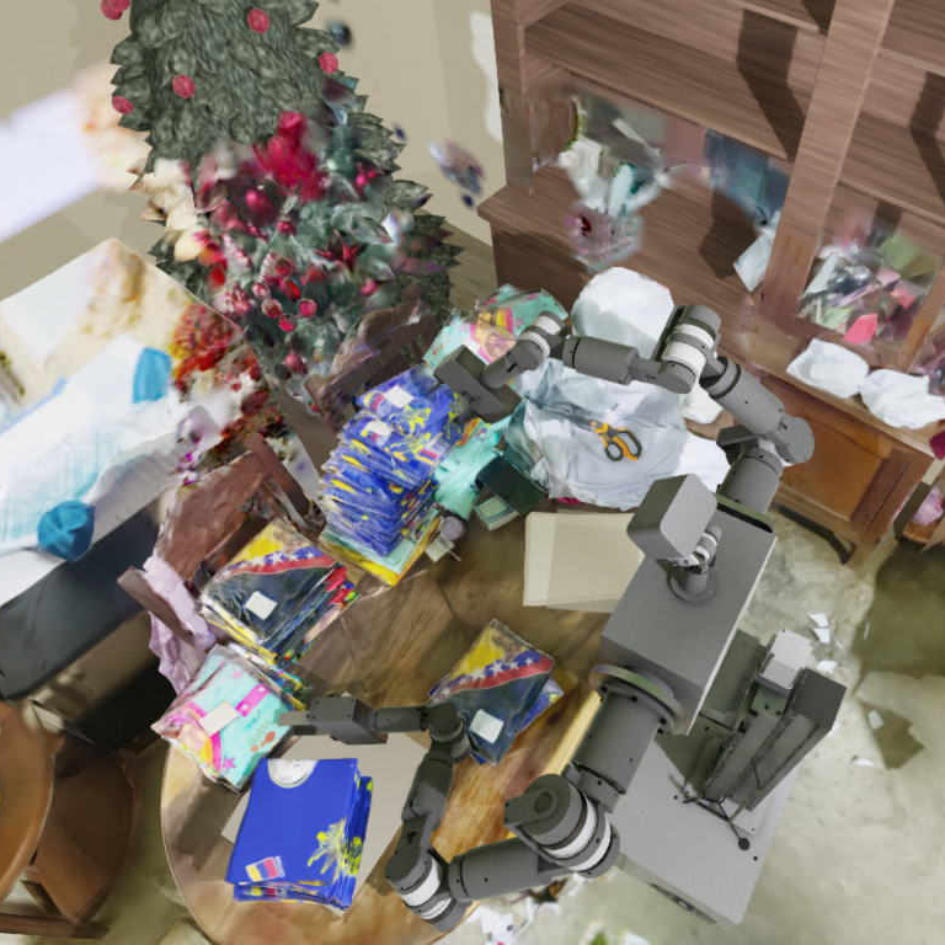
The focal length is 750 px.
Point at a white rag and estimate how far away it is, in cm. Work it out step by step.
Position in the image: (828, 357)
Opposite edges: (801, 353), (863, 384)
Apparent size = sqrt((863 - 801)^2 + (384 - 353)^2) = 69 px
Physical size: about 19.1 cm
Depth = focal length * physical size / apparent size = 750 * 19.1 / 69 = 207.6 cm
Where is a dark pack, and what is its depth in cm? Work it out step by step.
Position in the image: (252, 599)
Opposite edges: (232, 616), (306, 539)
Apparent size = sqrt((306 - 232)^2 + (616 - 539)^2) = 107 px
Physical size: about 20.1 cm
Depth = focal length * physical size / apparent size = 750 * 20.1 / 107 = 140.9 cm
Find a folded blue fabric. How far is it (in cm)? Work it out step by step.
Position in the image: (273, 829)
Opposite edges: (246, 810), (343, 829)
Apparent size = sqrt((343 - 246)^2 + (829 - 810)^2) = 99 px
Physical size: about 17.1 cm
Depth = focal length * physical size / apparent size = 750 * 17.1 / 99 = 129.5 cm
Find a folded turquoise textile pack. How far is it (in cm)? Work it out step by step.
Position in the image: (235, 699)
Opposite edges: (194, 690), (270, 750)
Apparent size = sqrt((270 - 194)^2 + (750 - 690)^2) = 97 px
Physical size: about 19.0 cm
Depth = focal length * physical size / apparent size = 750 * 19.0 / 97 = 146.9 cm
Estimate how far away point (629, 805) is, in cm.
184.2
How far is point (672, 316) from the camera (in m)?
1.272
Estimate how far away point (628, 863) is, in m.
1.842
